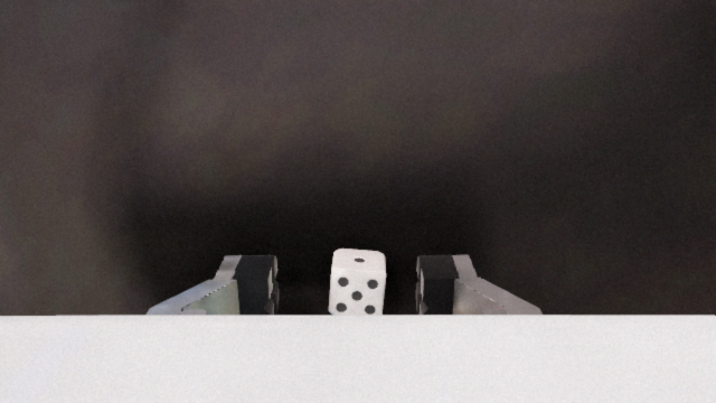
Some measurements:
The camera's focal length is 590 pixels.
how far away is the point at (351, 88) from the camera in this shot
In m, please. Answer in a sentence.
I'd estimate 0.164 m.
distance from camera to the point at (231, 380) (m)? Answer in a sentence.
I'd say 0.101 m.
Which is further off, the point at (525, 356) or the point at (321, 108)? Tell me briefly.
Farther: the point at (321, 108)
Depth comparison between the point at (339, 365) and the point at (60, 95): which is farther? Answer in a sentence.
The point at (60, 95) is further away.
From the camera, how far is the white die located at (349, 281) (m)? Answer in a sentence.
I'd say 0.167 m.
How far is the point at (422, 202) from where the picture was taken (m)? Tell me briefly.
Around 0.175 m.
How far apart are the white die located at (349, 281) and the point at (231, 380) in real space, point to point (m)? Tell me briefly.
~0.069 m
